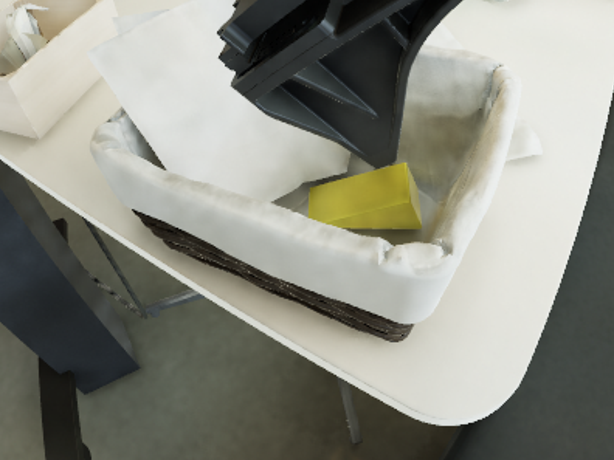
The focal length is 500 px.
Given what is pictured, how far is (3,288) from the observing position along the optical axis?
25.65 inches

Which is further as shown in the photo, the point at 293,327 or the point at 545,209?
the point at 545,209

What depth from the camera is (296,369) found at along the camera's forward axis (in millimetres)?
996

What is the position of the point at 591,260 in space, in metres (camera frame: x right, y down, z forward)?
(0.360, 0.038, 0.564)

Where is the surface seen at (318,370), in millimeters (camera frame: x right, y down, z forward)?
(25, 287, 992)

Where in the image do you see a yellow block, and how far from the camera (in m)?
(394, 189), 0.264 m

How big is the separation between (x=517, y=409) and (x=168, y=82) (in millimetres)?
444

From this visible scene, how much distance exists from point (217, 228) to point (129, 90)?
86 millimetres

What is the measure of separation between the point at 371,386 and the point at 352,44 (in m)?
0.157

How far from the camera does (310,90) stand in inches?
7.74

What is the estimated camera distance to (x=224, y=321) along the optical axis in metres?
1.070

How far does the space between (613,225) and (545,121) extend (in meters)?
0.351

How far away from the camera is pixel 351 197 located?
275 mm

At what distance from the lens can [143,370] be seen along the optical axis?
3.281 feet

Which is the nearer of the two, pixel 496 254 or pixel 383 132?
pixel 383 132

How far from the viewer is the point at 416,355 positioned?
0.243 meters

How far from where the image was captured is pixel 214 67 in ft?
0.861

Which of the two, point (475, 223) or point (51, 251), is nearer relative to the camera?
point (475, 223)
